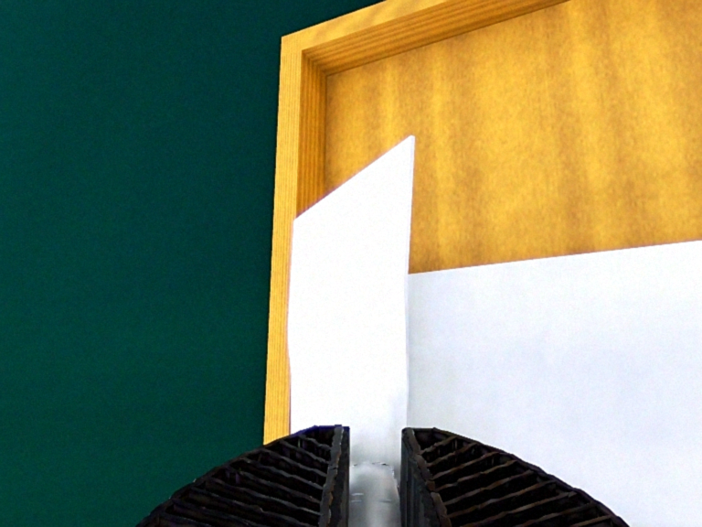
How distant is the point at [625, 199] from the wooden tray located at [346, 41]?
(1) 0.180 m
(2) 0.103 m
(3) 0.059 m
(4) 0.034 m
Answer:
2
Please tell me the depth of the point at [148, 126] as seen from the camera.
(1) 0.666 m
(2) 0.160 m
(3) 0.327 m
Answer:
3
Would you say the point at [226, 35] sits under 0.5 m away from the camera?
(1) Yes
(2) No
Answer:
1
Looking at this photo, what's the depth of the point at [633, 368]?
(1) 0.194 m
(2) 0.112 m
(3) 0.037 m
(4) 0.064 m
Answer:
1
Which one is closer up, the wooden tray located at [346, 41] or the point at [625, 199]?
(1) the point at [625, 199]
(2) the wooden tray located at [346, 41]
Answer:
1
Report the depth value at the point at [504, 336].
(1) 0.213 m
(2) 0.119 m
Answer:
1
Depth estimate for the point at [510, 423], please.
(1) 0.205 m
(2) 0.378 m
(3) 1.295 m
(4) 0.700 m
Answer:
1
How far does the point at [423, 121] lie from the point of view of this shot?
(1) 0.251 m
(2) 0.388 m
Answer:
1
